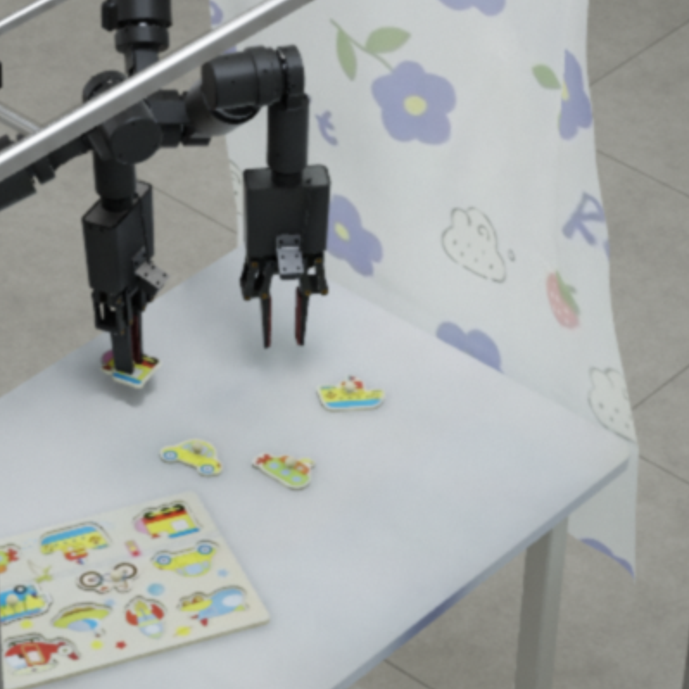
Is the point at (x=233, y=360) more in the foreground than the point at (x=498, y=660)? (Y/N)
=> Y
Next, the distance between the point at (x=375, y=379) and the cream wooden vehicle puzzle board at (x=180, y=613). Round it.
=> 0.5 m
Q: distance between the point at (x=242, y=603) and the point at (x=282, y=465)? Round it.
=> 0.2 m
